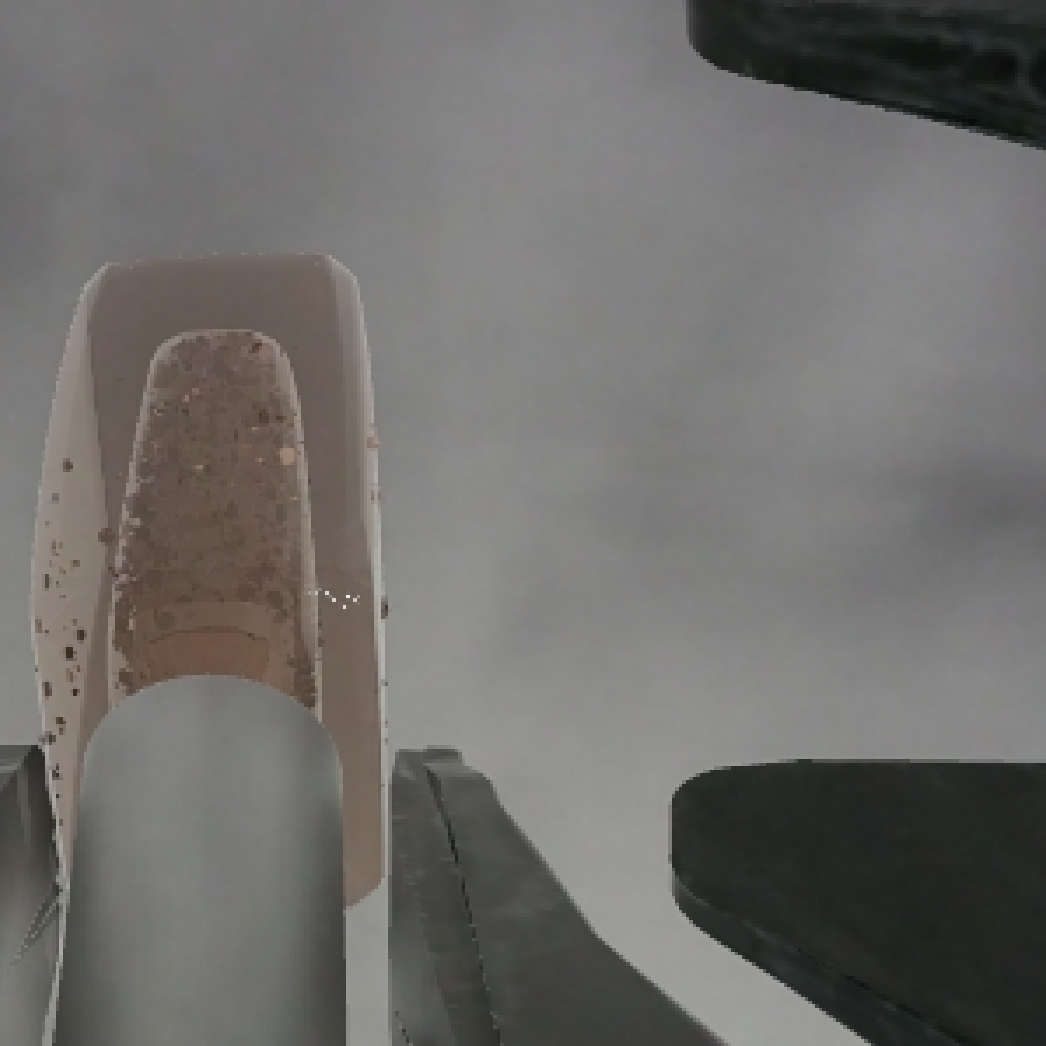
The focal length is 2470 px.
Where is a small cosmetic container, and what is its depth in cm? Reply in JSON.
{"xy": [190, 547], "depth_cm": 13.7}
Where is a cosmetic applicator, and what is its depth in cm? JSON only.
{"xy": [232, 1037], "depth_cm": 11.4}
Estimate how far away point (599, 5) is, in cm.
19.2
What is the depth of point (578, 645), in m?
0.23
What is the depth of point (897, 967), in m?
0.16
